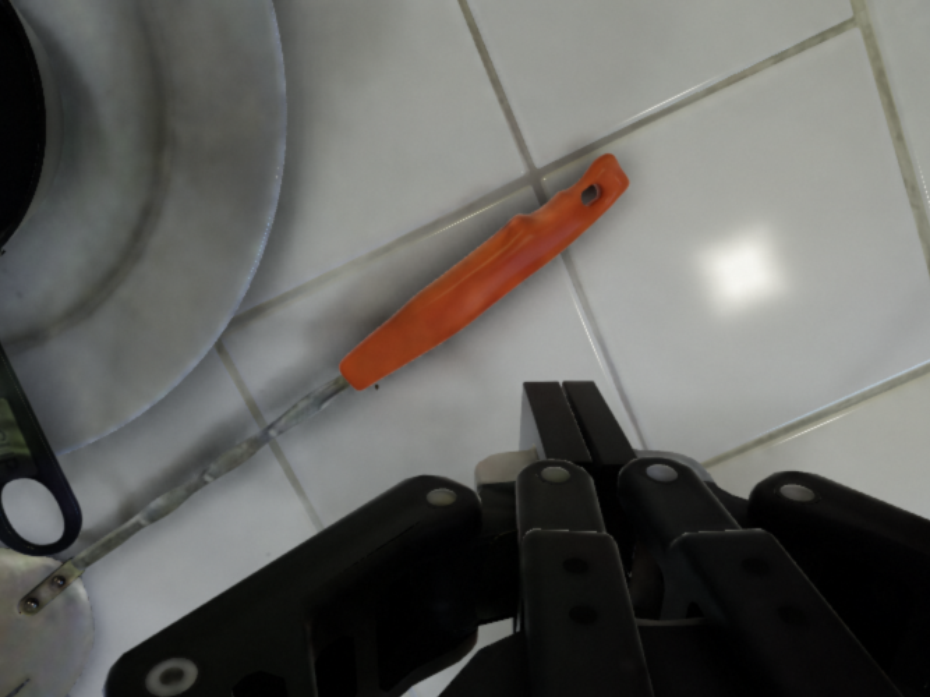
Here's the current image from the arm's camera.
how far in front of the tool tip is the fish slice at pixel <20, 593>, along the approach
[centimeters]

around 6.6 cm

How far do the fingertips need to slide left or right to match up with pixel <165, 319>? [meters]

0.102 m to the left

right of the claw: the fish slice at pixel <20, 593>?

no

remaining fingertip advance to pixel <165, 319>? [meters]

around 0.070 m

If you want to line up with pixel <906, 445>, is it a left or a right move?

right

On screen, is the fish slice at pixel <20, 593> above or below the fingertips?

below

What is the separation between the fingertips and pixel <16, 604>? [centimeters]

around 20.0 cm

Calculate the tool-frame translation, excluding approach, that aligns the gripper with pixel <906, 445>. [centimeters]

13.5 cm to the right; 5.2 cm down

